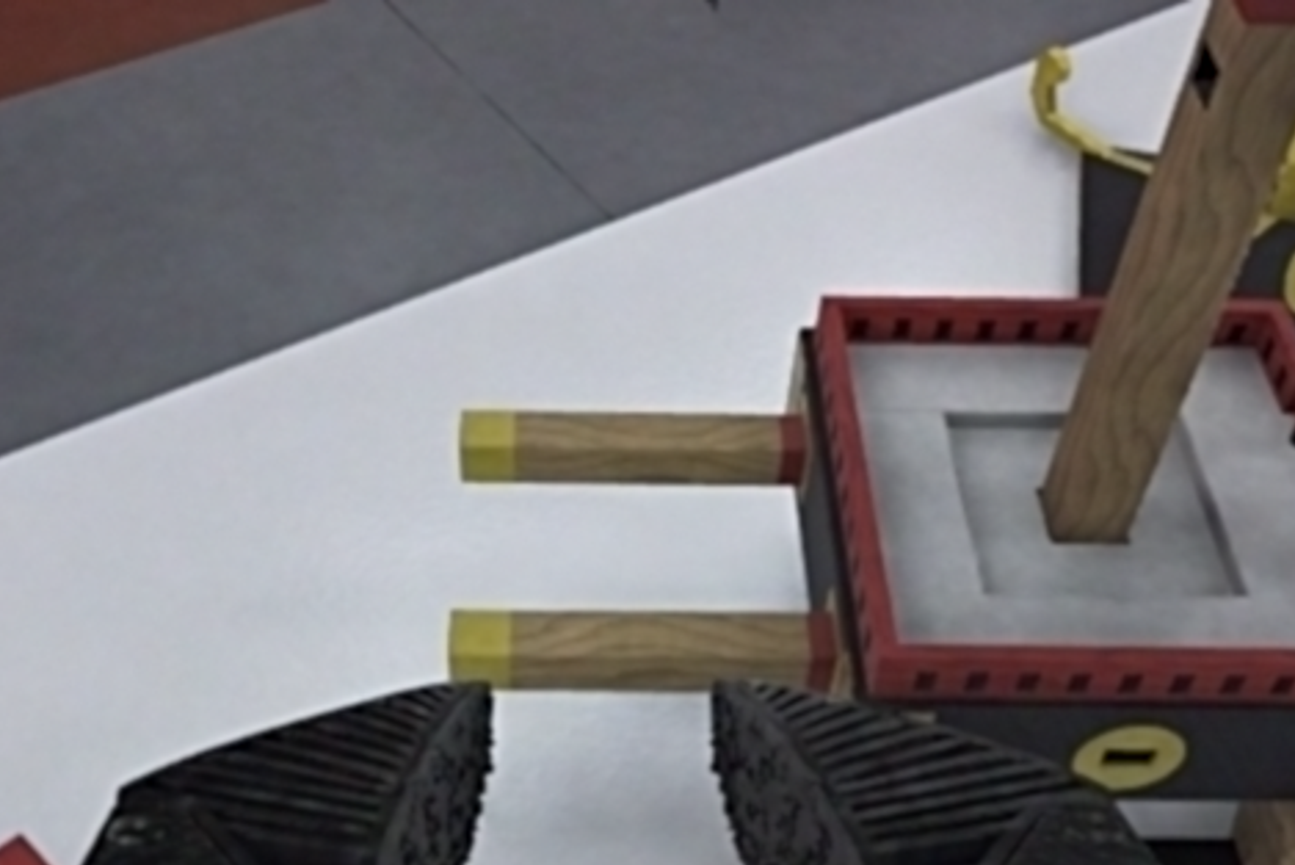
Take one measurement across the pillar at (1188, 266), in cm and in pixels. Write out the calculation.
Actual size ≈ 2.2 cm
Endpoints: (1126, 240), (1233, 285)
Size in the image = sqrt((1233 - 1126)^2 + (285 - 240)^2) = 116 px
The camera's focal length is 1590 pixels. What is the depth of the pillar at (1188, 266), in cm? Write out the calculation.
Depth = focal length * actual size / size in the image = 1590 * 2.2 / 116 = 30.2 cm
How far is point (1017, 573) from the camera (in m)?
0.341
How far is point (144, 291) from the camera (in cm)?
179.1
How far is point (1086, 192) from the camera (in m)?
0.554
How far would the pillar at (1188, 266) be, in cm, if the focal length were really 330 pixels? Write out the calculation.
Depth = focal length * actual size / size in the image = 330 * 2.2 / 116 = 6.3 cm
